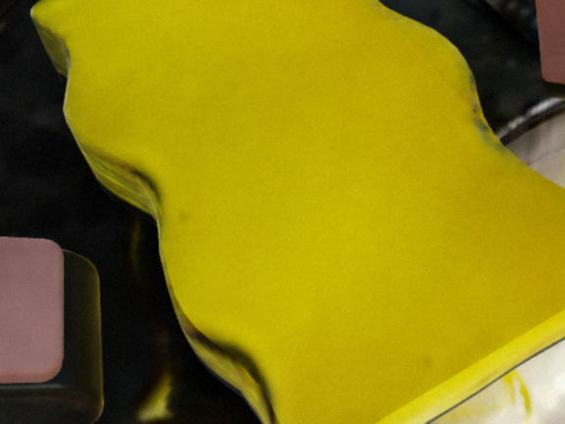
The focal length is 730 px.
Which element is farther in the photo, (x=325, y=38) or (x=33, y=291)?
(x=325, y=38)

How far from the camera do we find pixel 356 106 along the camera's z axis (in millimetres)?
136

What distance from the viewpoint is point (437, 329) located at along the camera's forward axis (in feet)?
0.38

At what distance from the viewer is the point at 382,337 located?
0.377 feet

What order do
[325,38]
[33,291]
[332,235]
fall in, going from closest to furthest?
[33,291], [332,235], [325,38]

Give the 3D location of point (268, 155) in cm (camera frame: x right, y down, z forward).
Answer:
(-0.3, -1.0, 13.1)

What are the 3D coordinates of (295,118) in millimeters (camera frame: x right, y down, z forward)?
(2, -17, 135)

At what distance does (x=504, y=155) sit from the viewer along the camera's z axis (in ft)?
0.43

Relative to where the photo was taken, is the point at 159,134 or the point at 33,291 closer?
the point at 33,291

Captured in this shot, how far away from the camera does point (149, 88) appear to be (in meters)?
0.14

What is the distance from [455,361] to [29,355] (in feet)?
0.20

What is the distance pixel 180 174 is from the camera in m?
0.13

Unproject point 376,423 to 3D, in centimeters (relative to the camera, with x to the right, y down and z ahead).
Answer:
(1.4, 3.1, 10.9)

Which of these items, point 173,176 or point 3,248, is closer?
point 3,248

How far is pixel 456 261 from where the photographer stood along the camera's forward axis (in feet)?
0.40

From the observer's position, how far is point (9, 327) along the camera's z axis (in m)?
0.10

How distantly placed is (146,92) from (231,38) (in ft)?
0.07

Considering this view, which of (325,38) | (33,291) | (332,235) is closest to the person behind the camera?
(33,291)

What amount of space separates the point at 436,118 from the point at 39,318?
0.08 metres

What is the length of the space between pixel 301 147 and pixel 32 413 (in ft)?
0.21

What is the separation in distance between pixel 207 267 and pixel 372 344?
0.097ft

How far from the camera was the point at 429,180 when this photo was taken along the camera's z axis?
0.13m

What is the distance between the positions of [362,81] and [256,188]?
3.0 cm
